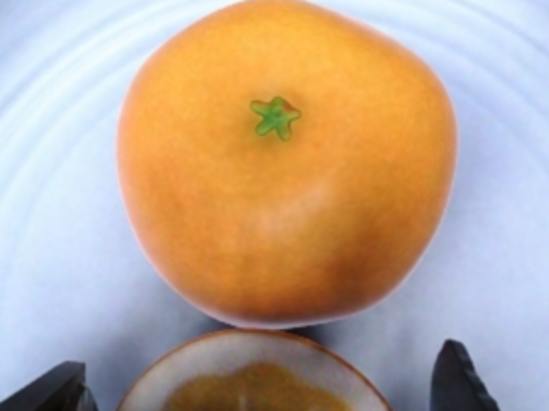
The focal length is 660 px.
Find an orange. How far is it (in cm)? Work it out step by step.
Pixel: (233, 134)
Edge pixels: (119, 112), (442, 220)
Span in pixels = sqrt((442 - 119)^2 + (220 - 112)^2) = 341 px
Real span ≈ 6.6 cm
Depth = focal length * real span / span in pixels = 660 * 6.6 / 341 = 12.8 cm
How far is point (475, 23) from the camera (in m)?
0.184
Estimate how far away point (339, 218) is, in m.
0.114
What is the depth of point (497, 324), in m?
0.157
